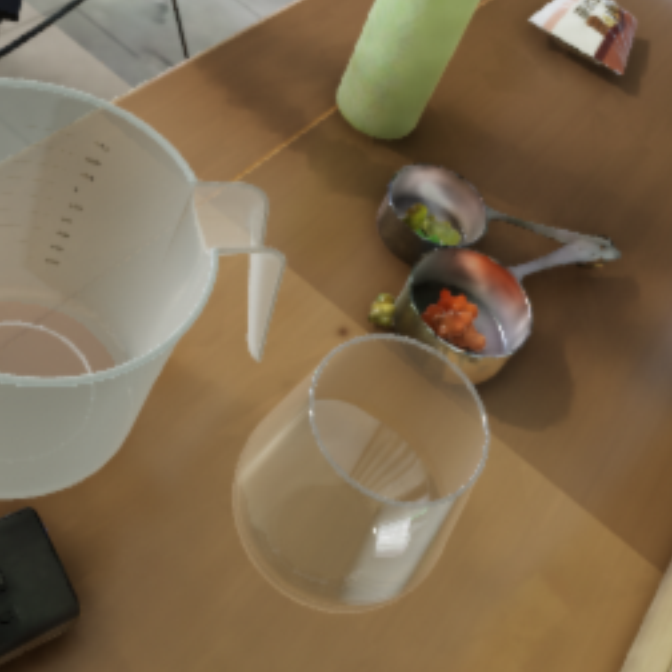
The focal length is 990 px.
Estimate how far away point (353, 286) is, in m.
0.54
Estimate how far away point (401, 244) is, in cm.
55.4
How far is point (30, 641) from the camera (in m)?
0.35
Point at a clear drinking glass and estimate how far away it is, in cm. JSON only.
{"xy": [414, 446], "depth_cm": 44.5}
